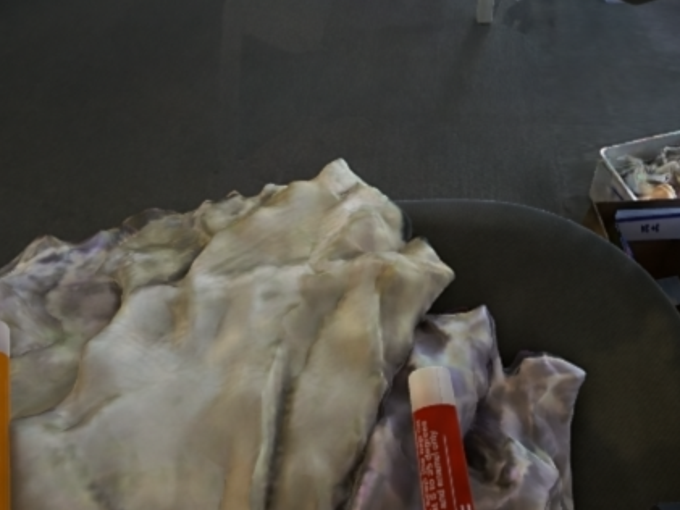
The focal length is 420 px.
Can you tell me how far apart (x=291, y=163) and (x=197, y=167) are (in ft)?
0.99

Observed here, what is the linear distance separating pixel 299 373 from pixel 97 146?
1699 millimetres

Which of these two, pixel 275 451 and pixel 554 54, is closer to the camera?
pixel 275 451

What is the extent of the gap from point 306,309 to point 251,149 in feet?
4.54

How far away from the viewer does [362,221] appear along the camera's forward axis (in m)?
0.25

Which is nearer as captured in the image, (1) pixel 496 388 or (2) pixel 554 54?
(1) pixel 496 388

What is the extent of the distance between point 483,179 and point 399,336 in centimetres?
117.6

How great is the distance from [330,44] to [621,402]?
1913 mm

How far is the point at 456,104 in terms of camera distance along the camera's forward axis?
1485 mm

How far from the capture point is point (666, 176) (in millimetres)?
973

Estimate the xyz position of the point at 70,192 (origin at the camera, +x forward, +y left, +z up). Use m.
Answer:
(1.531, 0.795, 0.190)

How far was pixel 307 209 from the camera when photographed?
0.27m

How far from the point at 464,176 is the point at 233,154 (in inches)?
30.24

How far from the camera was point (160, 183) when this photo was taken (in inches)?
58.66

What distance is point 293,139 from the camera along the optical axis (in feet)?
4.96

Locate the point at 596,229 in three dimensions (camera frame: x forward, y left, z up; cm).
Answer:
(81.6, -55.9, 5.5)

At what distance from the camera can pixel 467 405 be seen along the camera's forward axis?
0.559 feet

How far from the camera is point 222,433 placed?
173 mm

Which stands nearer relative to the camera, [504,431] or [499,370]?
[504,431]

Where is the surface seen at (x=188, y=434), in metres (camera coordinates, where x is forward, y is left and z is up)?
(0.174, 0.053, -0.068)

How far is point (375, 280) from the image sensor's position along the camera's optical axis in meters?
0.21
